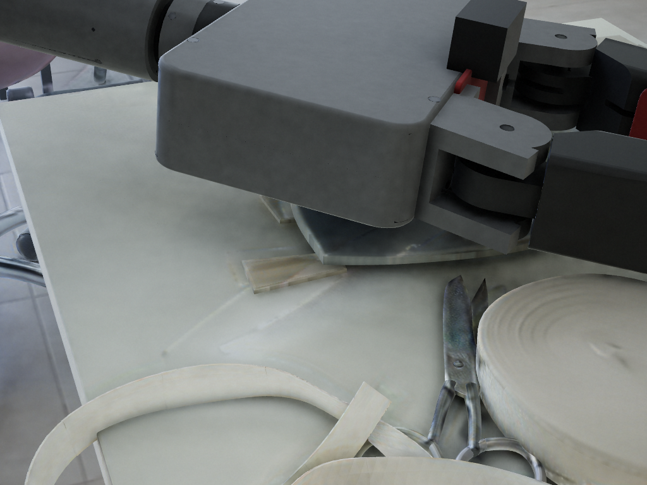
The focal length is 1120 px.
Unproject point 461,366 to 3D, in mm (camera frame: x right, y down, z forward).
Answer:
(50, 45, 408)

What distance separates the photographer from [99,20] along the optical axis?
1.696ft

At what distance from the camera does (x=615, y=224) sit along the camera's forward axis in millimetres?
417

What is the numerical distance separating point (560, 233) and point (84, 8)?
0.804ft

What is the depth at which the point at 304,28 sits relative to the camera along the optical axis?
49.4 centimetres

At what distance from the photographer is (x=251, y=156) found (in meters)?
0.443

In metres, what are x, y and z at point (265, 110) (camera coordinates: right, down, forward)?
(-0.022, -0.051, 0.431)

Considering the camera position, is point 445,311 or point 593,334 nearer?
point 593,334

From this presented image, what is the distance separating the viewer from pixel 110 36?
517 mm

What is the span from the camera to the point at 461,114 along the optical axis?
0.436 metres

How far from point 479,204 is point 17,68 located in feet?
3.481

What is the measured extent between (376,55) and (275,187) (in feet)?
0.254

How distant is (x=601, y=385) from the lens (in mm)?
376

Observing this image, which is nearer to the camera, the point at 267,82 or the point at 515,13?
the point at 267,82

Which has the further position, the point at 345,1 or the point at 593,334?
the point at 345,1

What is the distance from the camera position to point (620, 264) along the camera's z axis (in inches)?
16.73

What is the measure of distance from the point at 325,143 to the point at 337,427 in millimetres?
121
